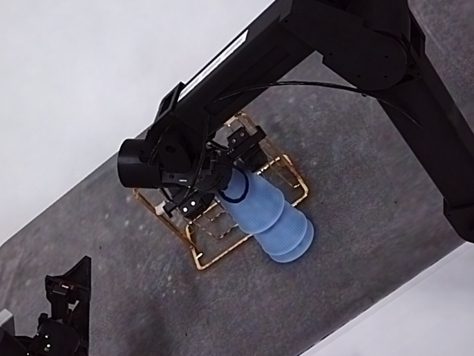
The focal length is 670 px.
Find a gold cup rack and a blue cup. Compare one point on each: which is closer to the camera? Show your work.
Gold cup rack: pixel (150, 207), depth ≈ 112.9 cm
Blue cup: pixel (279, 232), depth ≈ 99.8 cm
Depths: 99.8 < 112.9
Answer: blue cup
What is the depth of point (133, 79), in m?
1.530
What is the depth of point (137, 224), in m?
1.356
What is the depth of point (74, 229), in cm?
149.6
